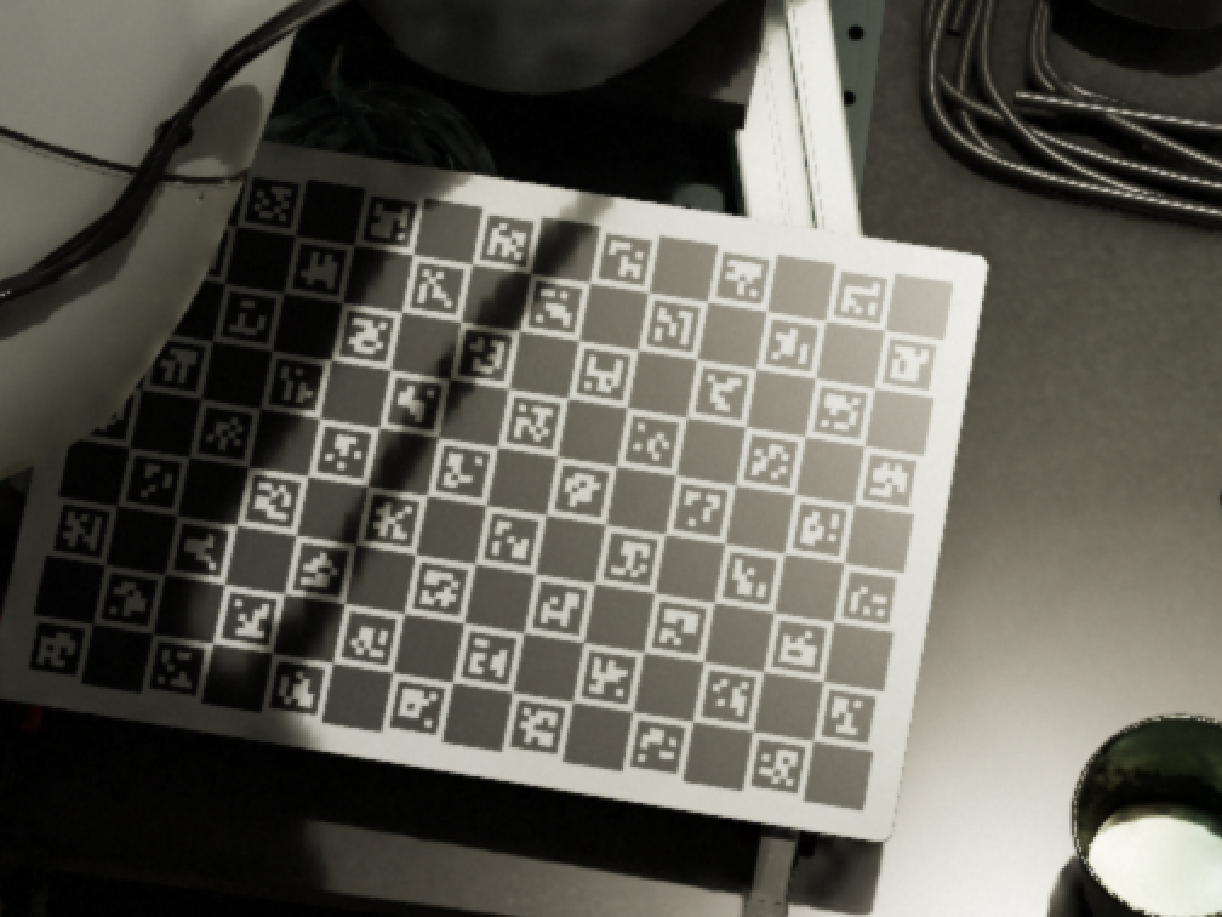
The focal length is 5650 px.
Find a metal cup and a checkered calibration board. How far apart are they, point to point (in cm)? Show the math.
Metal cup: at (1174, 813), depth ≈ 190.5 cm
Checkered calibration board: at (282, 537), depth ≈ 186.7 cm
Offset in the image plane ≈ 31.0 cm
Depth offset = 190.5 − 186.7 = 3.8 cm
Straight-line distance = √(offset in the image plane² + depth offset²) = √(31.0² + 3.8²) = 31.2 cm
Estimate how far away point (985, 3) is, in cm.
200.7
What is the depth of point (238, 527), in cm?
186.7
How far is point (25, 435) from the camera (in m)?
1.242
